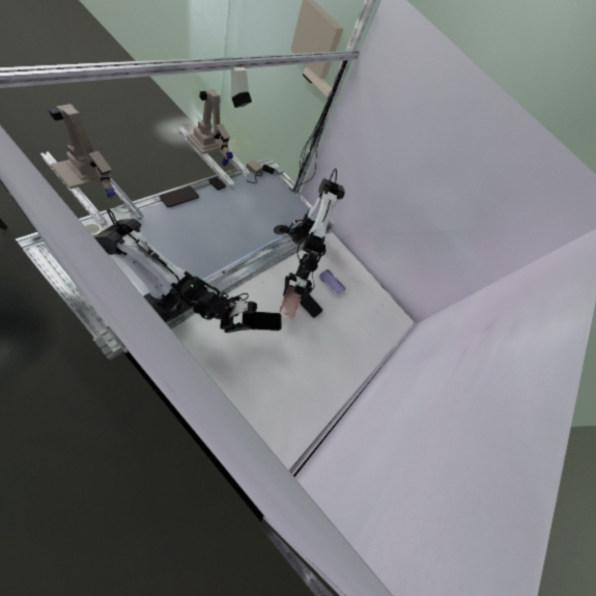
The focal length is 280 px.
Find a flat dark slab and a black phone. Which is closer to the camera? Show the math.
Flat dark slab: at (190, 192), depth: about 139.9 cm
Black phone: at (254, 318), depth: about 104.9 cm
Comparison: 104.9 < 139.9
Closer: black phone
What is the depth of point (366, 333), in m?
1.438
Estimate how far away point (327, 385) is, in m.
1.237
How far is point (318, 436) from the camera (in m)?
1.133
